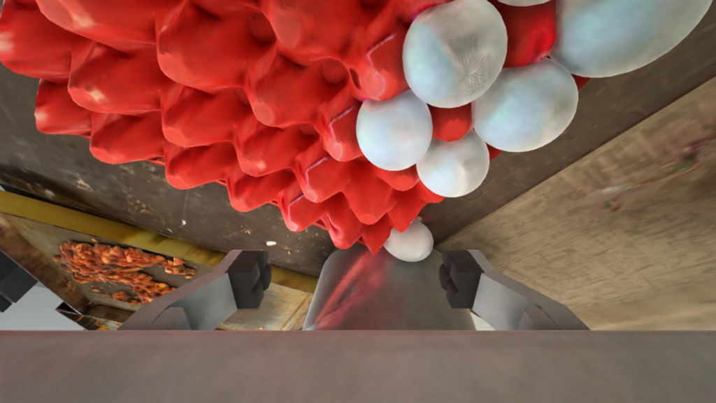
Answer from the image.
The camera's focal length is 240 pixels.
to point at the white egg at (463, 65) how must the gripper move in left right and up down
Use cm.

Move 4.2 cm to the right and 8.0 cm up.

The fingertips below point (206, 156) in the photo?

Yes.

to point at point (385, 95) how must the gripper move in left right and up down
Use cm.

Move 1.5 cm to the right and 7.0 cm up.

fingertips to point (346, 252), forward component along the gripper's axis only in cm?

Something like 15.2 cm.

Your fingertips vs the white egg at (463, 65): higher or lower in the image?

In the image, the fingertips appear lower than the white egg at (463, 65).

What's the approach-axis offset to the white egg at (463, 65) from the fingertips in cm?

It's 1.7 cm.

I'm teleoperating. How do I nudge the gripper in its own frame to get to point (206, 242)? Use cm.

The fingertips will meet point (206, 242) after a gripper-frame move of 20.7 cm to the left, 11.2 cm down and 19.1 cm forward.

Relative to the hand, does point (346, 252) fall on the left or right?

Easy: left.

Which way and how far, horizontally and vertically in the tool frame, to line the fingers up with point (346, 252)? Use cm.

To center point (346, 252) on the tool axis, the gripper moves 1.3 cm to the left and 10.2 cm down.

